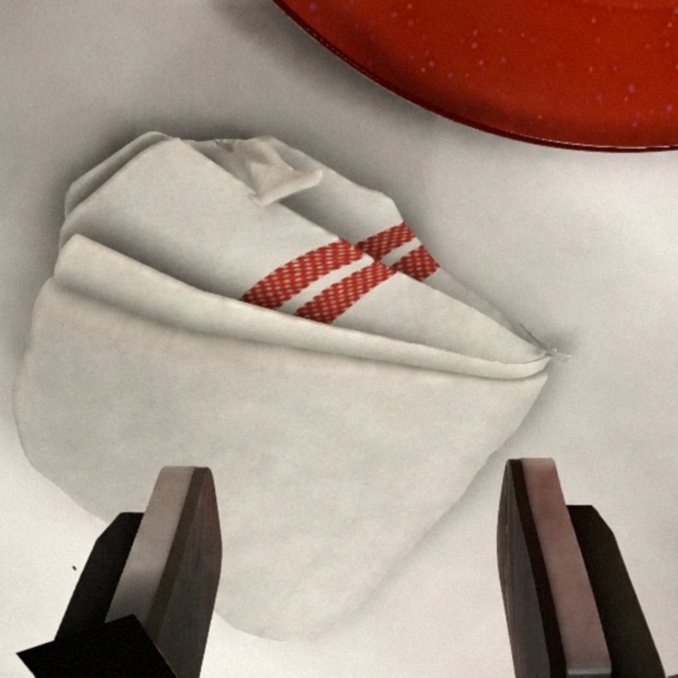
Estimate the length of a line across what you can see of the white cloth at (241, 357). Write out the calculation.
Physical size ≈ 16.4 cm
Edges: (64, 212), (437, 519)
Apparent size = √((437 - 64)² + (519 - 212)²) = 483 px
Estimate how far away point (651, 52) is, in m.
0.203
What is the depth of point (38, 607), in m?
0.353
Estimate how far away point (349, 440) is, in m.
0.260
